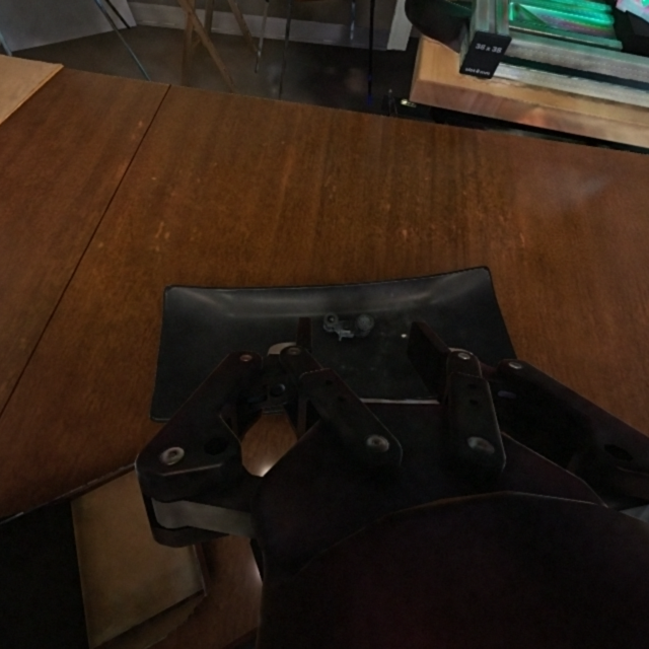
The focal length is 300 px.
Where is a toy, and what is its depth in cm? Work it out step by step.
Location: (366, 325)
Opposite edges: (322, 326), (373, 327)
Span in the image = √((373 − 322)² + (327 − 326)²) = 51 px
Actual span ≈ 4.1 cm
Depth = focal length × actual span ÷ span in the image = 300 × 4.1 ÷ 51 = 24.1 cm
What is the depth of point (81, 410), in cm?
22.0
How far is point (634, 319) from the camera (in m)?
0.278
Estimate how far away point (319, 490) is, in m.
0.068
